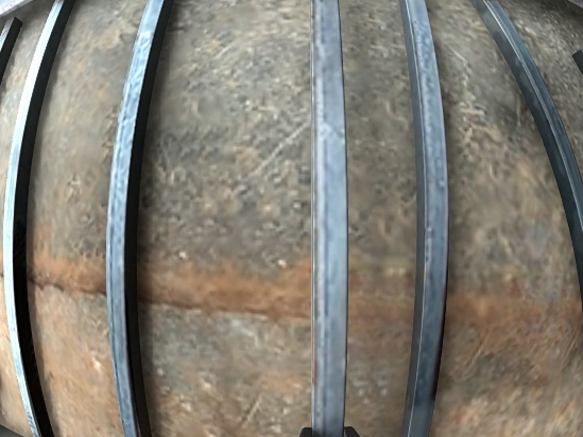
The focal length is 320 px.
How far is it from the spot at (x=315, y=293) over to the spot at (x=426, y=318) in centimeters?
5.5 cm.
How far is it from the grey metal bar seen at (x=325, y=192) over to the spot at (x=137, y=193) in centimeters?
8.9 cm.
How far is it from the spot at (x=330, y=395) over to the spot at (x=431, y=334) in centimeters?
5.3 cm.
